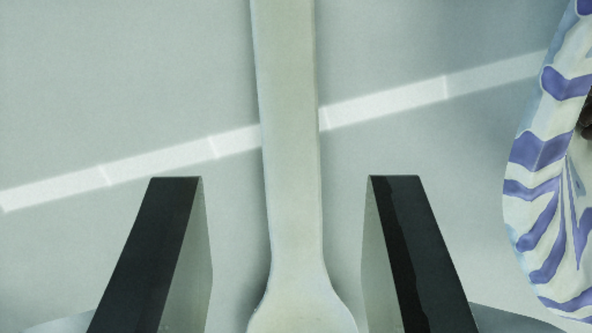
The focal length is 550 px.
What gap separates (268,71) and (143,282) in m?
0.070

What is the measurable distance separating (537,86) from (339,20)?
0.150ft

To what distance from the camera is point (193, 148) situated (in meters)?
0.138

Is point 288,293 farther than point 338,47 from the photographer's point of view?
Yes

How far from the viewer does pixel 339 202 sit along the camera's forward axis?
0.152 meters

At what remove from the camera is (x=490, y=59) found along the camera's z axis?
12.9 cm

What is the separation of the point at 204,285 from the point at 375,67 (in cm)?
6.9

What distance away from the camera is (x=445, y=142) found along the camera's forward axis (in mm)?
142

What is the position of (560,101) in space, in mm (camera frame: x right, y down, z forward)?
(44, -11, 91)

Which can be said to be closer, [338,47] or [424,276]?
[424,276]

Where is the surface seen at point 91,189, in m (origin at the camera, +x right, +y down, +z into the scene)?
(-0.053, 0.006, 0.143)

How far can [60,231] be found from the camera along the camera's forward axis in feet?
0.496

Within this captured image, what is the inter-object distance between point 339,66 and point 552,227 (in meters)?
0.057

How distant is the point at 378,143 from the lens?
0.462ft

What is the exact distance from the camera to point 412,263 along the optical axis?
6.3cm

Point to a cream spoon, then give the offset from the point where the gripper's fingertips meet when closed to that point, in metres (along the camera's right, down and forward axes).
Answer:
(283, 300), offset (-0.003, 0.031, 0.079)

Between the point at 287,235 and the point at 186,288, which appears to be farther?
the point at 287,235

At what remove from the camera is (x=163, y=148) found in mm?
137
